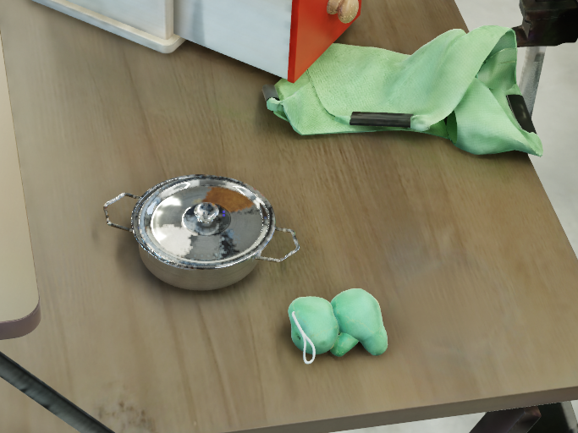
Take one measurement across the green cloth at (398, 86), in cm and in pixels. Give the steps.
Actual size ≈ 19.6 cm
Edge pixels: (277, 82), (520, 91)
Apparent size = sqrt((520 - 277)^2 + (91 - 82)^2) = 243 px
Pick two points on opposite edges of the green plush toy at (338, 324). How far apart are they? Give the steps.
Actual size ≈ 6.3 cm
Edge pixels: (291, 331), (382, 319)
Apparent size = sqrt((382 - 291)^2 + (331 - 319)^2) = 92 px
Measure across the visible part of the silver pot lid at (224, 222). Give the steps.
Actual size ≈ 9.9 cm
Edge pixels: (137, 222), (275, 222)
Apparent size = 275 - 137 = 138 px
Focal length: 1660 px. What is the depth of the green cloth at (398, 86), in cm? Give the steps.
Depth = focal length * actual size / apparent size = 1660 * 19.6 / 243 = 133.9 cm
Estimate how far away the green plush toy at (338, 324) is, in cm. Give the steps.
Depth = focal length * actual size / apparent size = 1660 * 6.3 / 92 = 113.7 cm
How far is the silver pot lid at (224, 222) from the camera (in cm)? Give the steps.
Depth = focal length * actual size / apparent size = 1660 * 9.9 / 138 = 119.1 cm
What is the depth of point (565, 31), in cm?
147.0
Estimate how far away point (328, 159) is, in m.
1.296
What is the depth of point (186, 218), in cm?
119.3
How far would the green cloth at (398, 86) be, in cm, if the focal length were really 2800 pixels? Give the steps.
Depth = focal length * actual size / apparent size = 2800 * 19.6 / 243 = 225.8 cm
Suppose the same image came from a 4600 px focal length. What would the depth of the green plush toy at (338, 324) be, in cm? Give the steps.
Depth = focal length * actual size / apparent size = 4600 * 6.3 / 92 = 315.0 cm
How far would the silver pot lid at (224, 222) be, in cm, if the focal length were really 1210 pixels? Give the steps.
Depth = focal length * actual size / apparent size = 1210 * 9.9 / 138 = 86.8 cm
